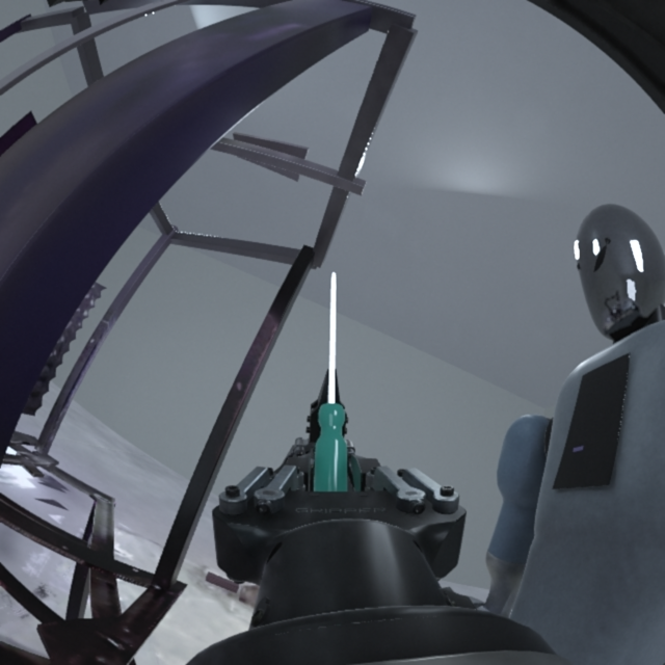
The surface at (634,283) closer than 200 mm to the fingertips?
nope
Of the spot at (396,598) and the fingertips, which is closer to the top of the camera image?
the fingertips
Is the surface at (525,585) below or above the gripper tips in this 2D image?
below
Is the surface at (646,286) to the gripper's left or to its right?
right
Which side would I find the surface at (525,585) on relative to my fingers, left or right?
right
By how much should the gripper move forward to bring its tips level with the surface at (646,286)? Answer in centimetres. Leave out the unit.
3.8
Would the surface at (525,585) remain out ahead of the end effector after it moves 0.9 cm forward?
yep
